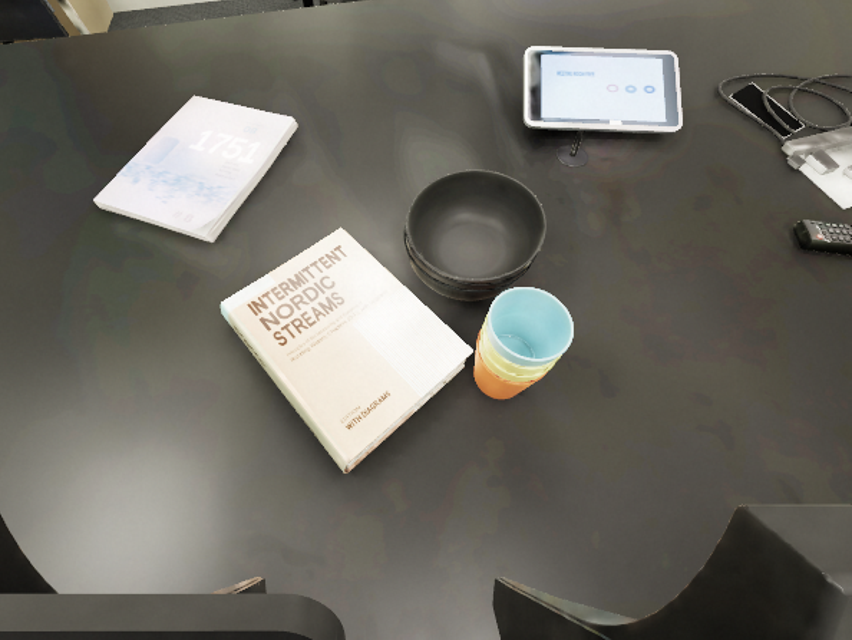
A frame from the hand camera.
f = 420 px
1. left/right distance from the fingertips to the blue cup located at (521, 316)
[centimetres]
14.3 centimetres right
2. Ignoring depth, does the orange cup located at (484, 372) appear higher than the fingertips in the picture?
Yes
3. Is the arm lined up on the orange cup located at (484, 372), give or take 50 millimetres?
No
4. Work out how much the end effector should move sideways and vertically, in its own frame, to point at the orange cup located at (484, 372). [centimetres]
10.3 centimetres right; 6.3 centimetres down
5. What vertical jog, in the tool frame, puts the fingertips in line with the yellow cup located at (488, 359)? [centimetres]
3.8 centimetres down
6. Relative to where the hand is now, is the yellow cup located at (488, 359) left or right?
Right
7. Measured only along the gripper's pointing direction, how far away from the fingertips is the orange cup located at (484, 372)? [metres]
0.295 metres
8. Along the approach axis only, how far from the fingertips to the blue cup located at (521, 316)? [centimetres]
31.0 centimetres
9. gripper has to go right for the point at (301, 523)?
No
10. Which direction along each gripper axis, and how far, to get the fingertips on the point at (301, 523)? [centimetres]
8.6 centimetres left; 20.5 centimetres down; 24.5 centimetres forward
